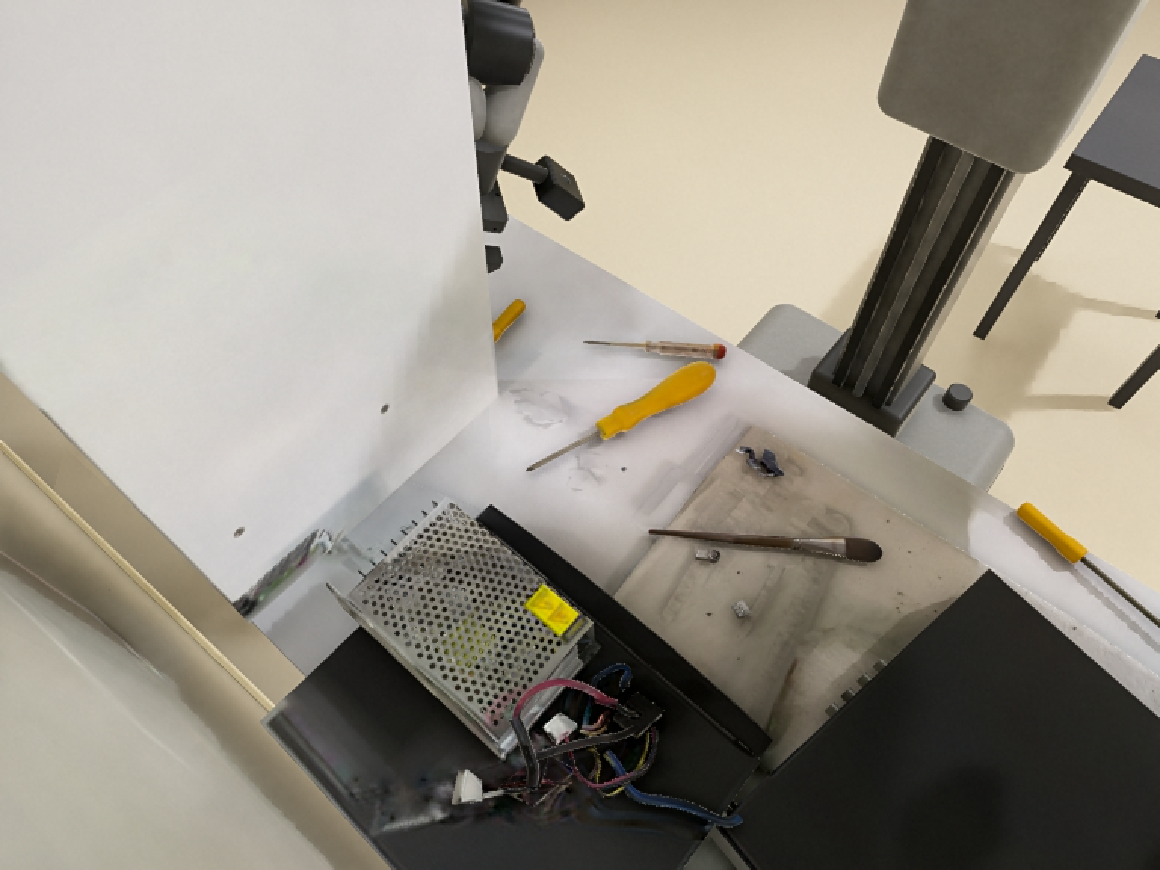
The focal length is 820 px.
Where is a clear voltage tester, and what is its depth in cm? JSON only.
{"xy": [715, 351], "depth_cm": 72.2}
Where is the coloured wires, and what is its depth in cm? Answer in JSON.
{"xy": [542, 768], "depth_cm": 48.8}
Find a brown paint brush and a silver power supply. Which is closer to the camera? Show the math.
Brown paint brush: at (869, 555), depth ≈ 61.8 cm
Silver power supply: at (491, 650), depth ≈ 50.9 cm
Compare the depths: 50.9 < 61.8
Answer: silver power supply
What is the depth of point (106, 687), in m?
0.414
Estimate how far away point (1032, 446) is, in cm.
153.5
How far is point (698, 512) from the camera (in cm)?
64.5
